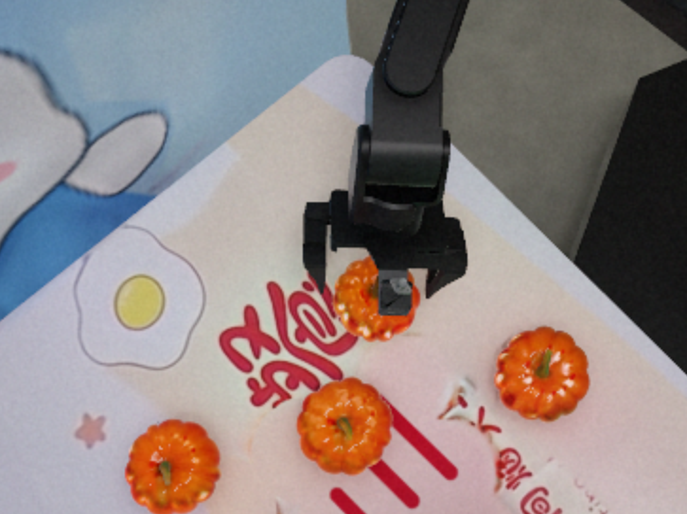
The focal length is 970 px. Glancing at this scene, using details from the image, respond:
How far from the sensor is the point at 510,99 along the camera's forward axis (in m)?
1.810

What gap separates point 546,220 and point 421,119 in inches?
39.85

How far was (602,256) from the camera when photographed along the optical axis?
1454 mm

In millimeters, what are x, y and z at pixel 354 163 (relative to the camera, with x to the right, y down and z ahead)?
(10, -77, 794)

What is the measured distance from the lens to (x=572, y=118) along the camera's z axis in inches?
70.48

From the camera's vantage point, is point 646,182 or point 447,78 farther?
point 447,78

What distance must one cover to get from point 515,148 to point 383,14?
0.380 metres

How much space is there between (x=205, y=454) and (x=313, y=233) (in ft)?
0.718

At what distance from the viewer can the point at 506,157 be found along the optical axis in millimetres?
1775

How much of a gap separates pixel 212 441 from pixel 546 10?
4.190 ft

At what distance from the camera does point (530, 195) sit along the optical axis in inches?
68.88

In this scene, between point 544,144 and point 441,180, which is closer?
point 441,180

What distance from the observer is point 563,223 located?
1.730 metres

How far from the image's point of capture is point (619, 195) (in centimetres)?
148.1

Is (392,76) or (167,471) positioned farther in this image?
(167,471)

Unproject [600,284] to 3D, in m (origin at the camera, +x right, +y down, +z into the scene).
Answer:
(0.386, 0.041, 1.441)

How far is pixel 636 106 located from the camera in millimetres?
1523
